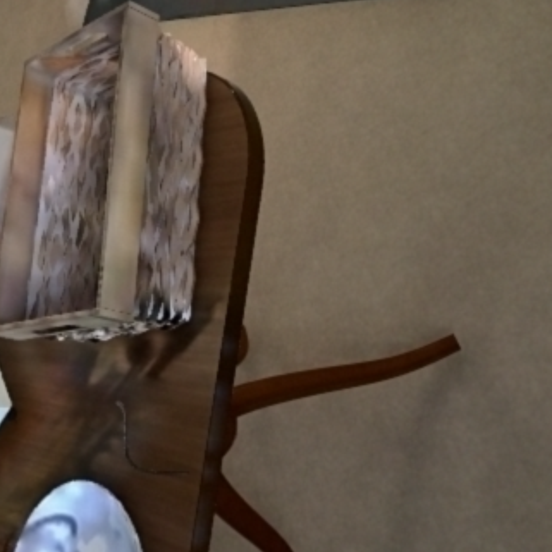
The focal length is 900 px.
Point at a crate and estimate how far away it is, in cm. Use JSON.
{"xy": [66, 226], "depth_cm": 100.2}
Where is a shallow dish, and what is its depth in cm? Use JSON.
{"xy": [98, 540], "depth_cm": 89.4}
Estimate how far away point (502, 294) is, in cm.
149.3
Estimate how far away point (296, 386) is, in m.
1.447
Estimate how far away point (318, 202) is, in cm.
185.0
